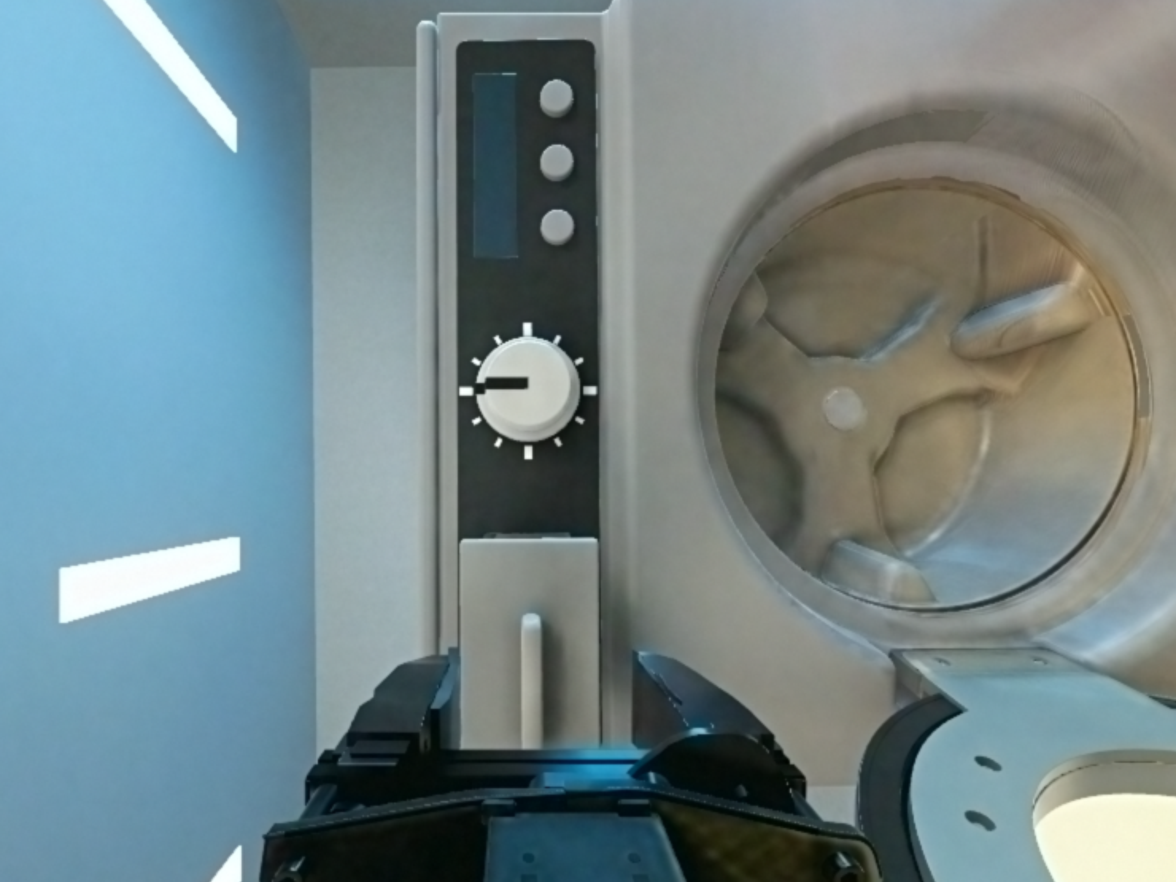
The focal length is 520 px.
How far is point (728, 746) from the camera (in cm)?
9.3
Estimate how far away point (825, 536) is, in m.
0.346
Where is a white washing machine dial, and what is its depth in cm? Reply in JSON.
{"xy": [526, 406], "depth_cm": 23.4}
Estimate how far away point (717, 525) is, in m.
0.237
